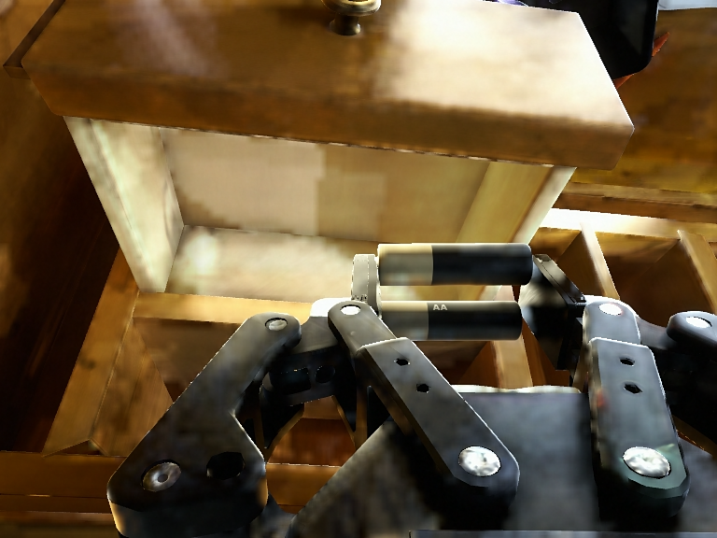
Comparing the surface at (667, 60) with the surface at (546, 68), the nearer to the camera is the surface at (546, 68).
The camera is separated from the thick battery seen at (396, 313) by 0.165 meters.
The distance between the lens and the surface at (172, 431) is 0.085 meters.
